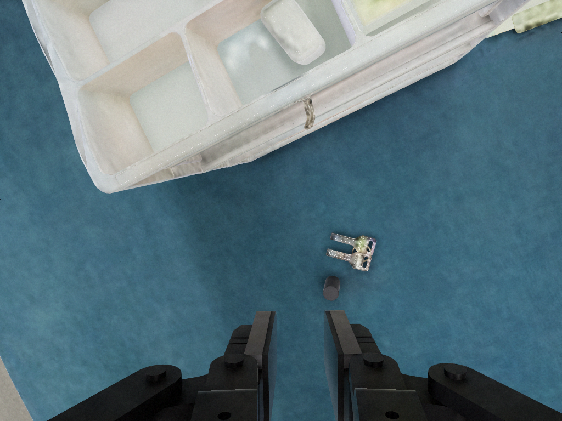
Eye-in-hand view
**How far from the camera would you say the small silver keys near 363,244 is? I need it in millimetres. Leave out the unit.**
416

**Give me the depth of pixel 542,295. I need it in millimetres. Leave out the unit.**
400

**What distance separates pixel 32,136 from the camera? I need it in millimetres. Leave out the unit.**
459

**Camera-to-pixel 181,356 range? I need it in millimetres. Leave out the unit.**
479

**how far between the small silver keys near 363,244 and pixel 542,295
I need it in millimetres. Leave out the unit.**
169

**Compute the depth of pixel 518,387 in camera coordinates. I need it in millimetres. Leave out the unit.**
421

